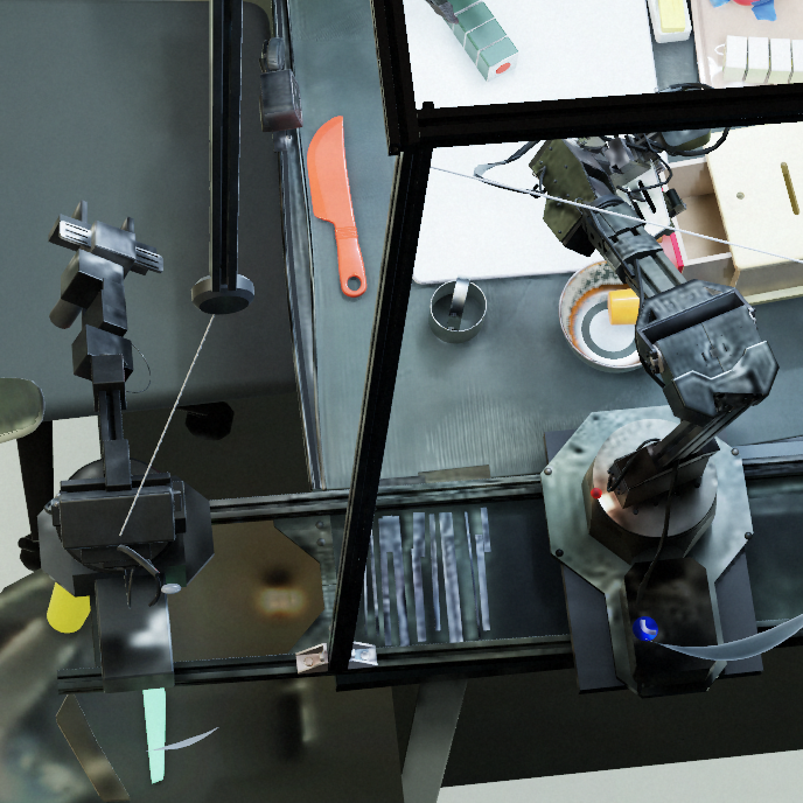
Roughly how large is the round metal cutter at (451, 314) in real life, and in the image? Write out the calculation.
True size ≈ 6.4 cm
Edges: (430, 329), (483, 294)
Apparent size = sqrt((483 - 430)^2 + (329 - 294)^2) = 64 px
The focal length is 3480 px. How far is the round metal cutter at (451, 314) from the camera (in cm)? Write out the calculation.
Distance = focal length * true size / apparent size = 3480 * 6.4 / 64 = 348.0 cm
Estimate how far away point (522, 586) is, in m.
3.467
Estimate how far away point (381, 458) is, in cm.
282.1
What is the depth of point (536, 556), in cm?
348.0
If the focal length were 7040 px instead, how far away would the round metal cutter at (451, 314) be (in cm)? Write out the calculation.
Distance = focal length * true size / apparent size = 7040 * 6.4 / 64 = 704.0 cm
